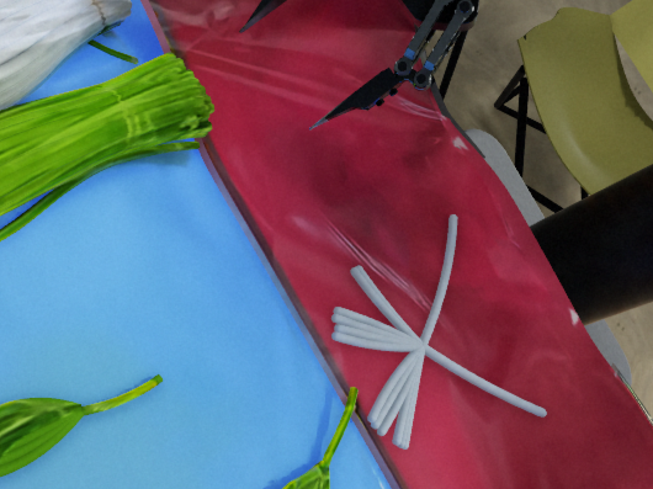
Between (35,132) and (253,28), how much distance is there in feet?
0.729

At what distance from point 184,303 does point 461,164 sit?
1.087 feet

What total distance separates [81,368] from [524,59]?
39.24 inches

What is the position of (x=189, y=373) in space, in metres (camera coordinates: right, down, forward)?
(-0.088, 0.083, 0.447)

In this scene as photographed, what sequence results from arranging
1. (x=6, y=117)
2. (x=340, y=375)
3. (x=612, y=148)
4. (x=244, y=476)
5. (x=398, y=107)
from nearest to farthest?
1. (x=6, y=117)
2. (x=244, y=476)
3. (x=340, y=375)
4. (x=398, y=107)
5. (x=612, y=148)

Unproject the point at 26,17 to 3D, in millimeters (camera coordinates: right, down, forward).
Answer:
(-183, -138, 417)

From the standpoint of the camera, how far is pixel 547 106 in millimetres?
1239

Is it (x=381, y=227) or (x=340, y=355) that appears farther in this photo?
(x=381, y=227)

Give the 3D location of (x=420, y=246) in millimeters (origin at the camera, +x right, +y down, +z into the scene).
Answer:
(81, 2, 604)

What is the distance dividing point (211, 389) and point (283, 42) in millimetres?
292

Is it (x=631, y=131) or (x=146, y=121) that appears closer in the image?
(x=146, y=121)

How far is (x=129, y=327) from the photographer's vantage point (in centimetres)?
43.5

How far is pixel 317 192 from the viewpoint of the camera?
0.563 meters

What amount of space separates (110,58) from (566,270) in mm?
508

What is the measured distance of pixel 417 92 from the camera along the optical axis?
2.247 ft

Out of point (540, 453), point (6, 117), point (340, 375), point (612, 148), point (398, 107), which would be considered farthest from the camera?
point (612, 148)

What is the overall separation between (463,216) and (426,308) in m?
0.111

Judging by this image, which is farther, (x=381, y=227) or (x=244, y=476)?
(x=381, y=227)

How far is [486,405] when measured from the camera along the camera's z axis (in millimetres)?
585

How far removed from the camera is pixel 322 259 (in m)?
0.541

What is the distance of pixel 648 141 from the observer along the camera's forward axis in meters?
1.481

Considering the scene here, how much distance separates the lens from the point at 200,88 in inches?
19.25

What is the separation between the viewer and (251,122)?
1.796 ft
